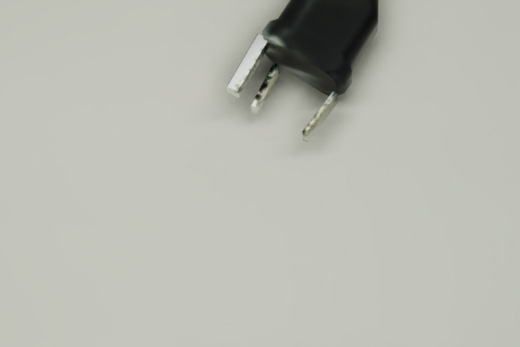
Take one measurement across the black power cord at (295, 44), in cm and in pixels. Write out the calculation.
Actual span: about 3.1 cm
Edges: (265, 27), (351, 78)
Span in the image = sqrt((351 - 265)^2 + (78 - 27)^2) = 100 px
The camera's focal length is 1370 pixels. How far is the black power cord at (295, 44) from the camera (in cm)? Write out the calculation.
Distance = focal length * actual span / span in the image = 1370 * 3.1 / 100 = 42.5 cm
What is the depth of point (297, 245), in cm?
41.7
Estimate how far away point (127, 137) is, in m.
0.432
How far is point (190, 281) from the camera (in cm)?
41.5
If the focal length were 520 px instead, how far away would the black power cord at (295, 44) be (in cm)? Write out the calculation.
Distance = focal length * actual span / span in the image = 520 * 3.1 / 100 = 16.1 cm
